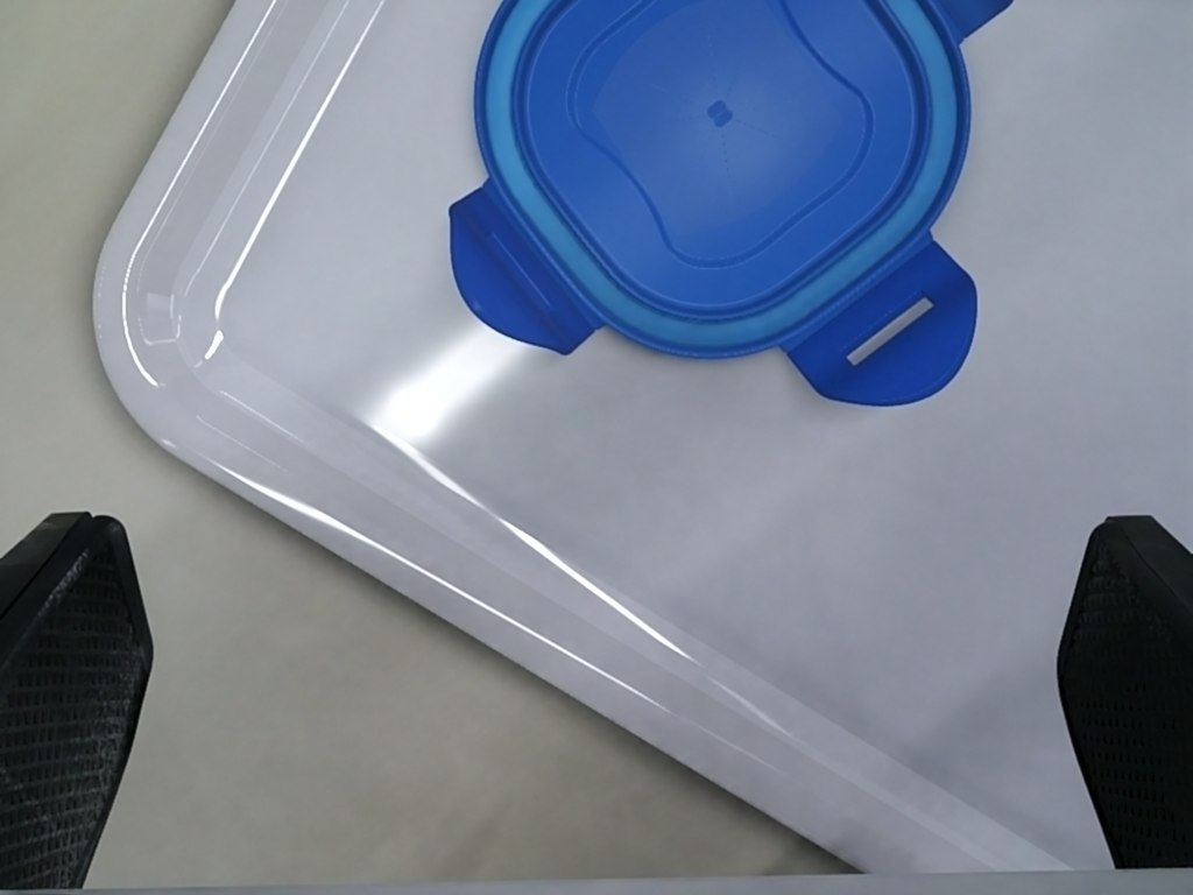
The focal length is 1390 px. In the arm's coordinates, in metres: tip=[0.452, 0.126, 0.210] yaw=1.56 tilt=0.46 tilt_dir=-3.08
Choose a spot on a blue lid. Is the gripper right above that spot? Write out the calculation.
Blue lid: pixel (775, 132)
Where the gripper would land: (619, 424)
Offset right in the image ≈ 0.027 m
Offset up in the image ≈ 0.053 m
Image right, in the arm's axes = (cos(yaw), sin(yaw)) = (cos(1.56), sin(1.56)) = (0.011, 1.000)
Image up, in the arm's axes = (-sin(yaw), cos(yaw)) = (-1.000, 0.011)
Move = offset right × image right + offset up × image up = 0.027 × (0.011, 1.000) + 0.053 × (-1.000, 0.011) = (-0.053, 0.028) m
New position = tip + move = (0.452, 0.126) + (-0.053, 0.028) = (0.399, 0.154) m
Length of the move = √((-0.053)² + 0.028²) = 0.060 m
Lined up (within 0.02 m)? 0.060 ≥ 0.02, so no
